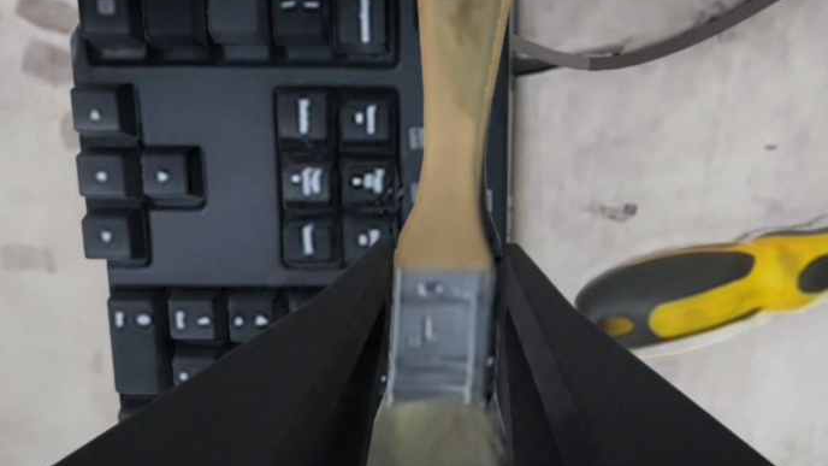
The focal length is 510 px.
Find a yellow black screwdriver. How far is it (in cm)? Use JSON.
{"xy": [698, 288], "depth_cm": 15.7}
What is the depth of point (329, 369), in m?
0.063
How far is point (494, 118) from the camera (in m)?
0.162
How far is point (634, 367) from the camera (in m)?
0.065
